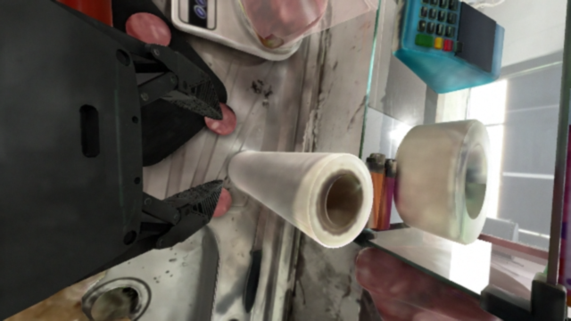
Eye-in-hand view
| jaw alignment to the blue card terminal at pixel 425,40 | right by 229 mm, then up by 121 mm |
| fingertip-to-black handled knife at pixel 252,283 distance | 252 mm |
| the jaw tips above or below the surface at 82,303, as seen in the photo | above |
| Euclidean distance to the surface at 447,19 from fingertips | 298 mm |
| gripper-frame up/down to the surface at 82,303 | down by 258 mm |
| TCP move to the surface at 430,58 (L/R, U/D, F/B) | right by 241 mm, then up by 105 mm, then forward by 22 mm |
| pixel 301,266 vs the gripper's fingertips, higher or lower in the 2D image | lower |
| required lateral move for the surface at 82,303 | left |
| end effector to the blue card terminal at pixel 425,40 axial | 15 mm |
